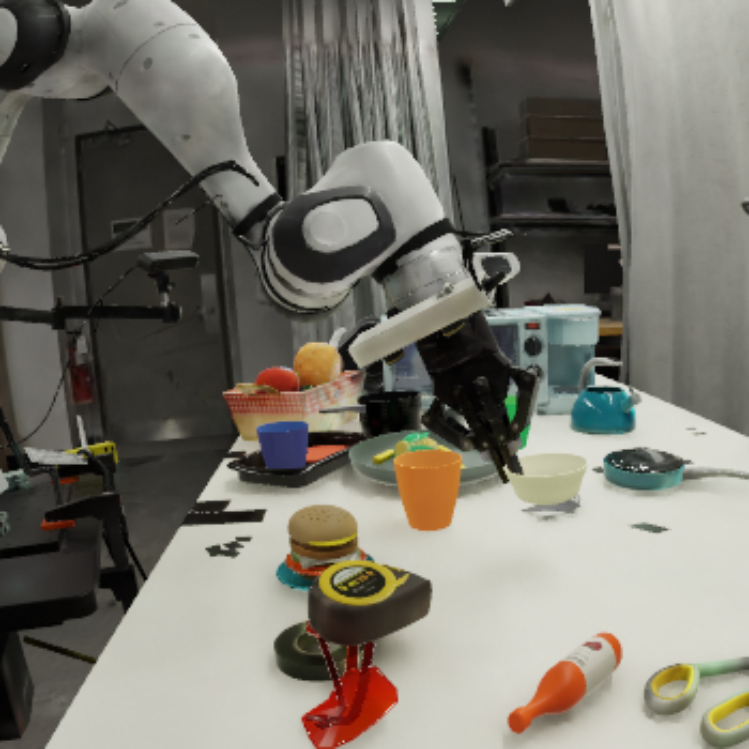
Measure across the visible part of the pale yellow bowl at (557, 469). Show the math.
Actual span ≈ 7.0 cm
Edge pixels: (507, 479), (581, 479)
Span in pixels = 581 − 507 = 74 px
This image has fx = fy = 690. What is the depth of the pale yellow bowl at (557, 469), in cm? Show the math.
Depth = focal length × actual span / span in pixels = 690 × 7.0 / 74 = 65.3 cm
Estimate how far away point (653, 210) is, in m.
1.904
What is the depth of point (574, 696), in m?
0.409
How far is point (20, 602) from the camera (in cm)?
62.3
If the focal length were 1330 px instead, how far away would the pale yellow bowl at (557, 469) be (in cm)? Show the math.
Depth = focal length × actual span / span in pixels = 1330 × 7.0 / 74 = 125.8 cm
